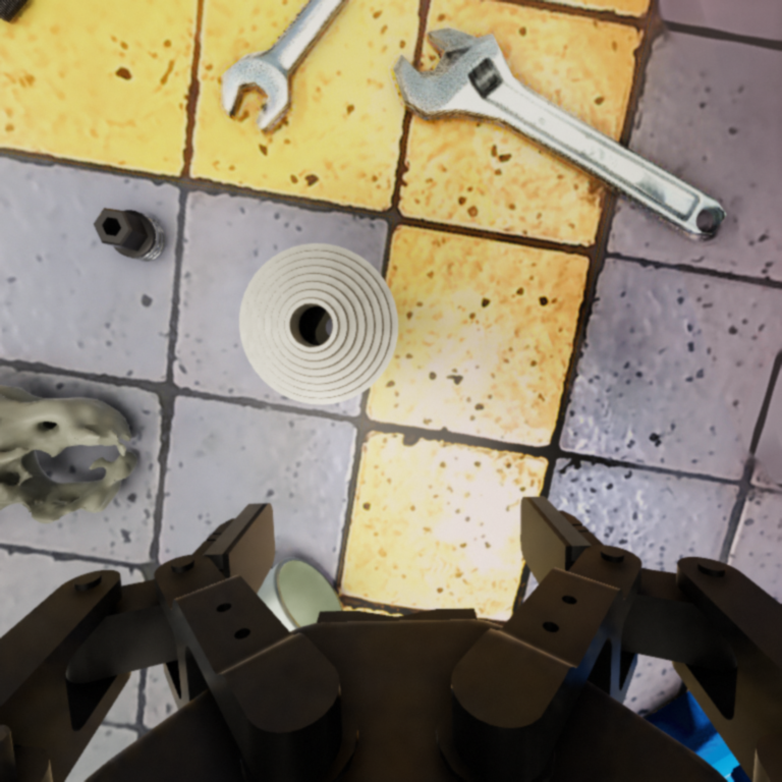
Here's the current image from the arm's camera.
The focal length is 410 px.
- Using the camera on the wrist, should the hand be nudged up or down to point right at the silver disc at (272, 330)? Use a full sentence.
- To aim directly at the silver disc, the end effector must shift, in its own camera frame, up.
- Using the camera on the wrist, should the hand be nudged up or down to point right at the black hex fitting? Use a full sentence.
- To aim directly at the black hex fitting, the end effector must shift, in its own camera frame, up.
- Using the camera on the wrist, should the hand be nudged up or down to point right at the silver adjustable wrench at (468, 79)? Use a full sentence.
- To aim directly at the silver adjustable wrench at (468, 79), the end effector must shift, in its own camera frame, up.
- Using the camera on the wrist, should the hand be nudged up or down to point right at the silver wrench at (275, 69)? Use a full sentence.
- To aim directly at the silver wrench at (275, 69), the end effector must shift, in its own camera frame, up.
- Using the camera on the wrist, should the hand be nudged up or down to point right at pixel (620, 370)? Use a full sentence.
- To aim directly at pixel (620, 370), the end effector must shift, in its own camera frame, up.
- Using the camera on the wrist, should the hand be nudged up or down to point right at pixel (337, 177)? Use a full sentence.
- To aim directly at pixel (337, 177), the end effector must shift, in its own camera frame, up.
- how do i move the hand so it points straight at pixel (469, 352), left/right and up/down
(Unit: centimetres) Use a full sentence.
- The horizontal and vertical correction to target pixel (469, 352) is 5.7 cm right and 5.5 cm up.
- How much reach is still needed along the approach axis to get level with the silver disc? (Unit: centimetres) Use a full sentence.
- The forward distance from the fingertips along the gripper's axis to the silver disc is 4.3 cm.
